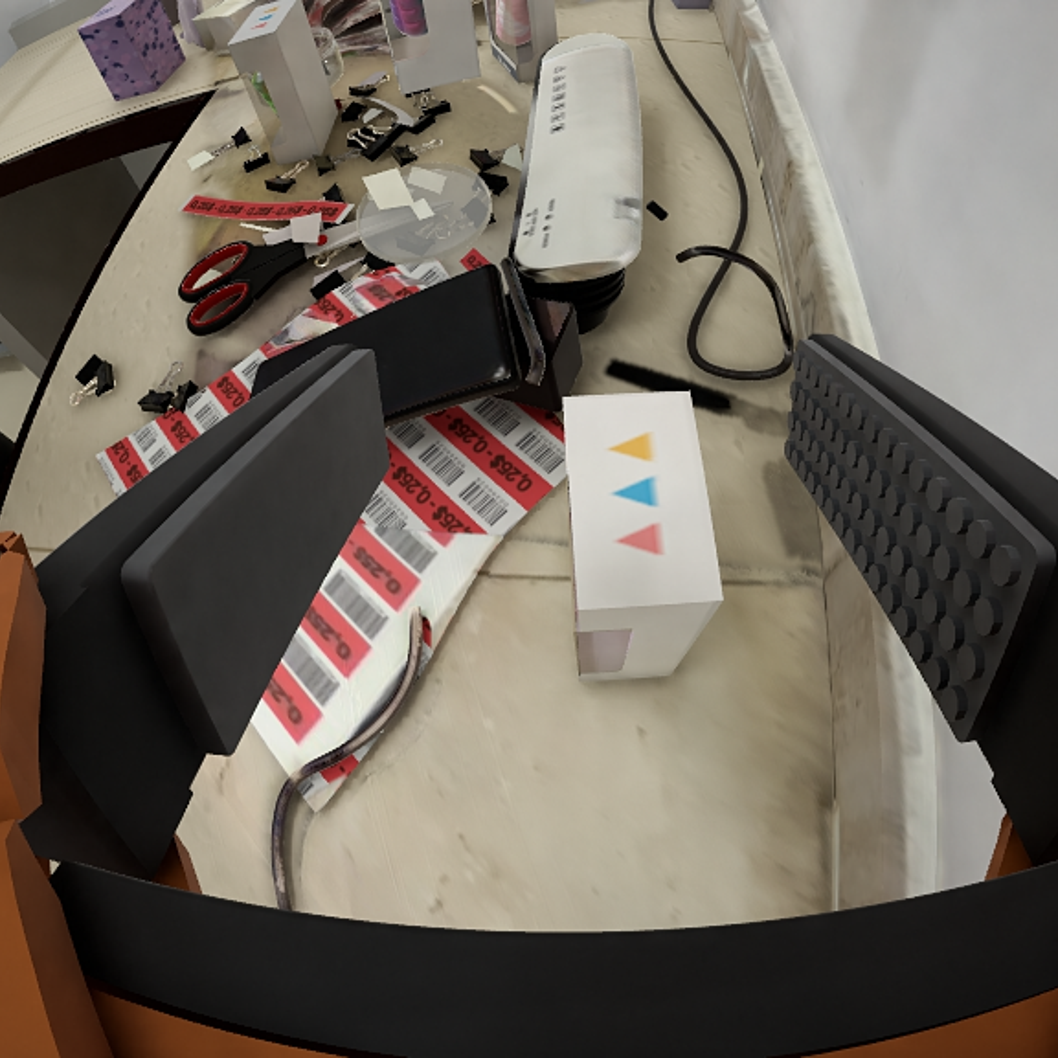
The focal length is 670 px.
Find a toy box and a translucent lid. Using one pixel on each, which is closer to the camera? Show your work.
Toy box: pixel (640, 574), depth ≈ 21.1 cm
Translucent lid: pixel (441, 190), depth ≈ 45.8 cm
Depths: 21.1 < 45.8
Closer to the camera: toy box
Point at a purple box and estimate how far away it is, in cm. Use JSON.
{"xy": [144, 57], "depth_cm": 57.1}
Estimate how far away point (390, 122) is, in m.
0.529
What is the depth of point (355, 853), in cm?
30.2
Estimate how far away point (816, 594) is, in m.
0.347
